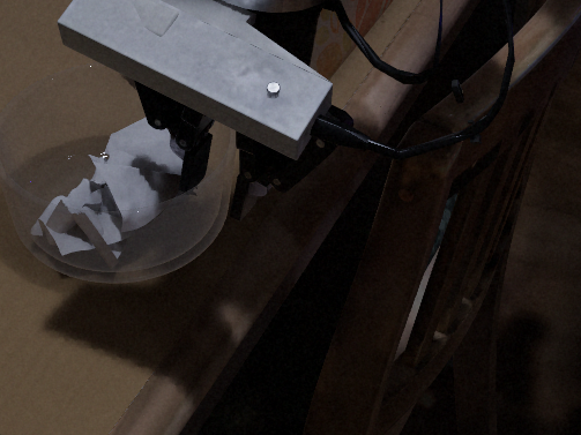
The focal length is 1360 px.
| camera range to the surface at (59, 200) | 0.845 m |
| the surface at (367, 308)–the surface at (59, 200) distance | 0.210 m |
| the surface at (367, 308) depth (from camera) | 0.888 m |
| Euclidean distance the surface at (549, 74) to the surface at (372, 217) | 0.451 m |
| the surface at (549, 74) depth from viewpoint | 0.892 m |
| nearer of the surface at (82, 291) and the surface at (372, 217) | the surface at (82, 291) |
